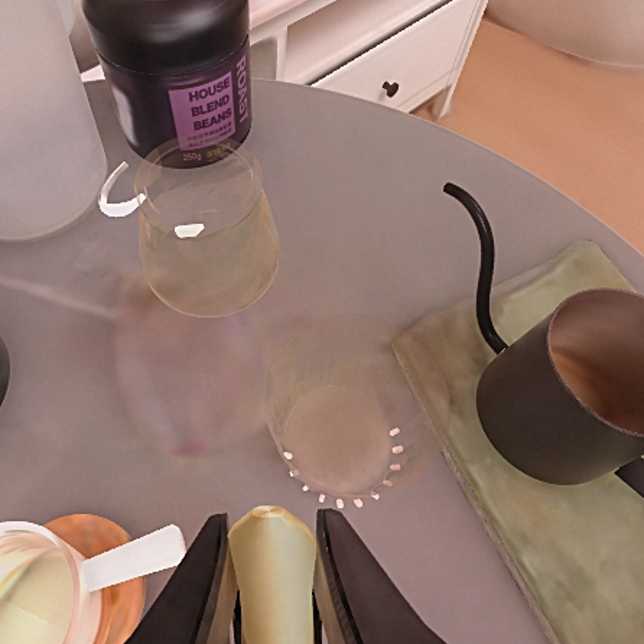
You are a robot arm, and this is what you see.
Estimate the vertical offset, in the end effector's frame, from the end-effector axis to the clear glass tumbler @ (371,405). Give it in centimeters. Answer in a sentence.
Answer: The gripper's vertical error to the clear glass tumbler @ (371,405), expressed in its own frame, is 9.7 centimeters down.
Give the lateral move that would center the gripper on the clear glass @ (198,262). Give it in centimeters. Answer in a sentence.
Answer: Seen from the wrist camera, the clear glass @ (198,262) is offset from the fingertips by 3.4 centimeters left.
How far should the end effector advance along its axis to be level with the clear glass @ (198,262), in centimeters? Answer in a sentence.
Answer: Only counting the approach direction, the clear glass @ (198,262) is forward of the fingertip plane by 21.1 centimeters.
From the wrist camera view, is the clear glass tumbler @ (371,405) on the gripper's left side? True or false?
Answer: false
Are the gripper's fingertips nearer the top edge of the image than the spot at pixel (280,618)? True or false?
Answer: True.
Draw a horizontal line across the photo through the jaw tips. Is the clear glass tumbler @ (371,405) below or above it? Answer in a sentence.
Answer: In the photo, the clear glass tumbler @ (371,405) is above the jaw tips.
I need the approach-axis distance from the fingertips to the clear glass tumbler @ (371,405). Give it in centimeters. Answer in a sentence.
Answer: Depth-wise, along the approach, the clear glass tumbler @ (371,405) lies in front of the fingers by 19.9 centimeters.
